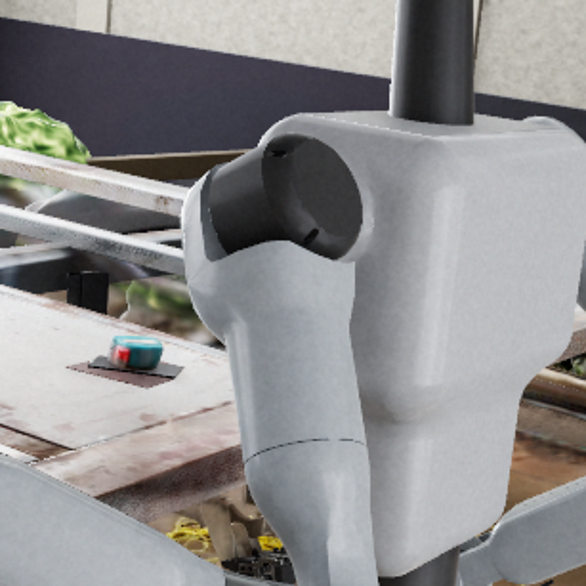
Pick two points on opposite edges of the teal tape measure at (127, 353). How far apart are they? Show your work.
Actual size ~ 6.9 cm
Edges: (107, 353), (161, 353)
Size in the image = 161 - 107 = 54 px
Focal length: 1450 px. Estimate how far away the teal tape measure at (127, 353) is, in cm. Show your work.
Depth = focal length * actual size / size in the image = 1450 * 6.9 / 54 = 185.3 cm
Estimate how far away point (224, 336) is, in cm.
105.0
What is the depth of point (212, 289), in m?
1.043
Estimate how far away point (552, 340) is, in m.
1.312
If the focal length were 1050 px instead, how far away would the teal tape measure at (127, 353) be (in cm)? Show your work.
Depth = focal length * actual size / size in the image = 1050 * 6.9 / 54 = 134.2 cm
